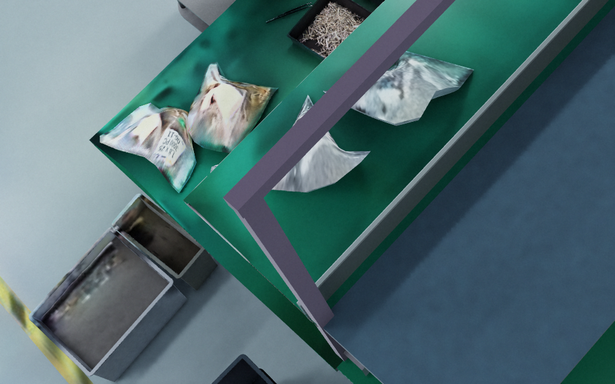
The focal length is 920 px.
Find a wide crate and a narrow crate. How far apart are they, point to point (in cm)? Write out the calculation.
Wide crate: at (101, 339), depth ≈ 284.7 cm
Narrow crate: at (173, 254), depth ≈ 294.4 cm
Difference in the image plane ≈ 32.9 cm
Depth difference = 294.4 - 284.7 = 9.7 cm
Distance = sqrt(difference in the image plane^2 + depth difference^2) = sqrt(32.9^2 + 9.7^2) = 34.3 cm
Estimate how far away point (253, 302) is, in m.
2.97
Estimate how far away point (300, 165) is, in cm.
182.1
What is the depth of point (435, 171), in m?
1.80
